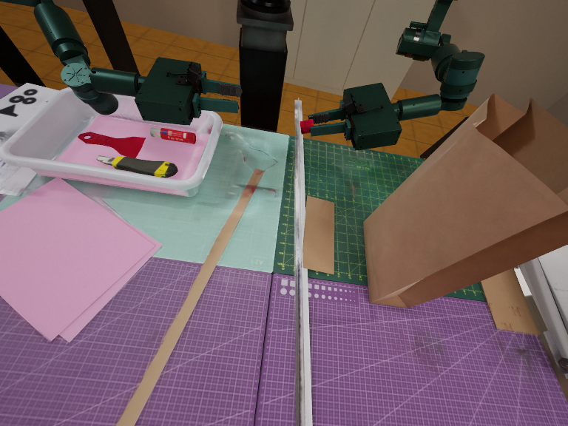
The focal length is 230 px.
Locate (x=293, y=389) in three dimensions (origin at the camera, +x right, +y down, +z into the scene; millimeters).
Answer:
(17, 305, 398)

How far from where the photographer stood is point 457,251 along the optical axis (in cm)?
28.9

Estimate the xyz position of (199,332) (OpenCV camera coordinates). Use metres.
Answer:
(-0.155, 0.219, 0.422)

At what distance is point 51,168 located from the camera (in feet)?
1.543

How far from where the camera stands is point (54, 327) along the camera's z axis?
39.3 centimetres

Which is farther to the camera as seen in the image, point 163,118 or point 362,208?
point 362,208

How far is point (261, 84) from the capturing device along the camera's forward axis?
73.4 cm

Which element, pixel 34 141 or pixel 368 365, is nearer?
pixel 368 365

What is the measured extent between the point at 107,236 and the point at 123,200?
0.093 metres

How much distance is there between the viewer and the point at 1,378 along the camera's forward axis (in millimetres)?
354

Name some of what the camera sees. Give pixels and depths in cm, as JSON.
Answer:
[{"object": "pink paper sheets", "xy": [57, 225], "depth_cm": 48.2}, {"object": "long narrow cardboard strip", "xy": [126, 417], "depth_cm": 34.9}, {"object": "long metal ruler", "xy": [305, 418], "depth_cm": 36.9}, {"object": "brown kraft paper bag", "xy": [501, 153], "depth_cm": 23.0}, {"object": "mint green cutting mat", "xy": [228, 163], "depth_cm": 63.9}]

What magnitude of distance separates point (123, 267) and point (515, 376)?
0.810 m

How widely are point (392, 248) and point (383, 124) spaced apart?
251mm

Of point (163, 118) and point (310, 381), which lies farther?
point (163, 118)

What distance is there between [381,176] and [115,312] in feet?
2.380

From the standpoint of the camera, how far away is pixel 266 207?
58.2cm

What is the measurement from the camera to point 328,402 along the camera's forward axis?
0.395m

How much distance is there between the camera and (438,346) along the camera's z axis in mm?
467
